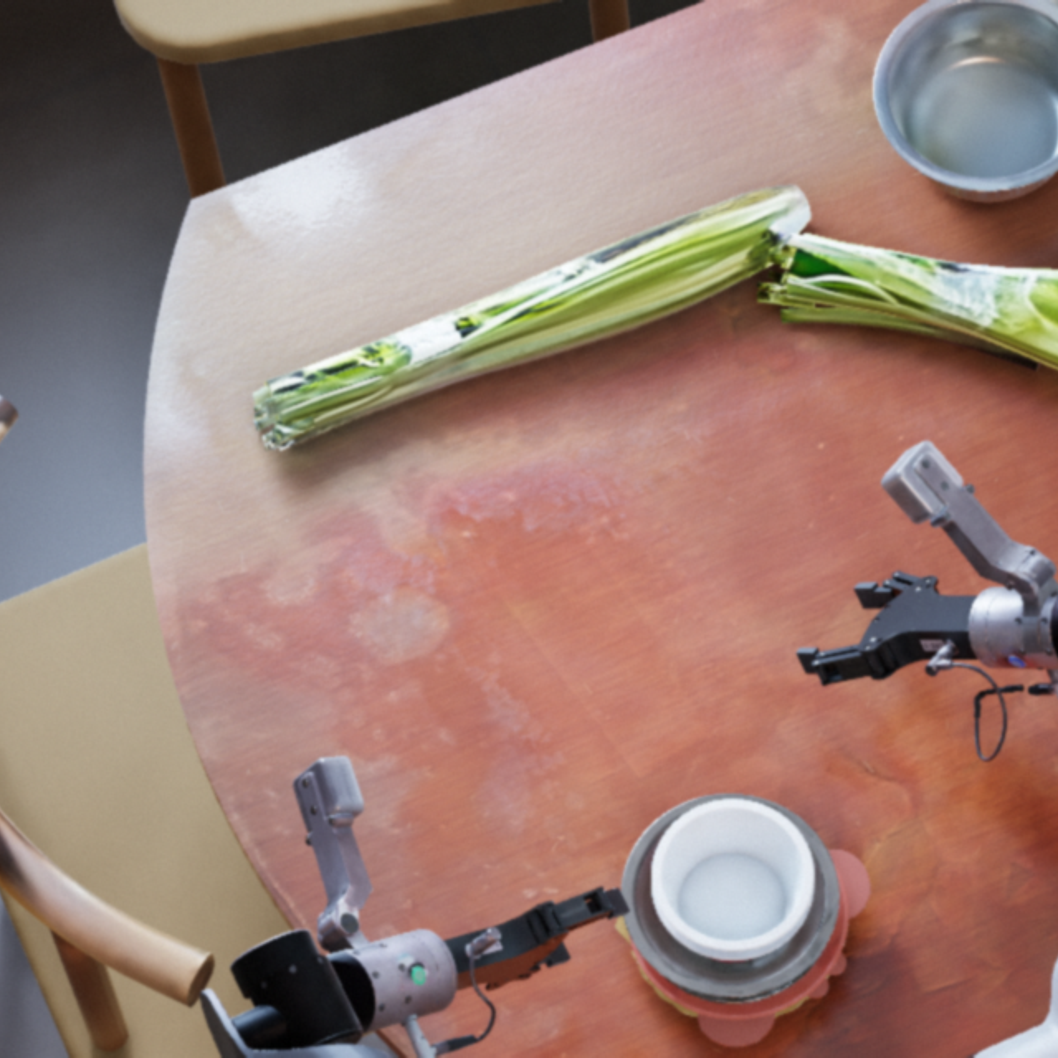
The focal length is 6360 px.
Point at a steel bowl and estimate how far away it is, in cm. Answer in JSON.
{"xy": [1015, 108], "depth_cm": 472.9}
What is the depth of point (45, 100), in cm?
563.3
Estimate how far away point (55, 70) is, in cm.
564.5
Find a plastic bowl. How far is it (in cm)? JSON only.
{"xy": [701, 867], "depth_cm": 444.0}
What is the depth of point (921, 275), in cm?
462.2
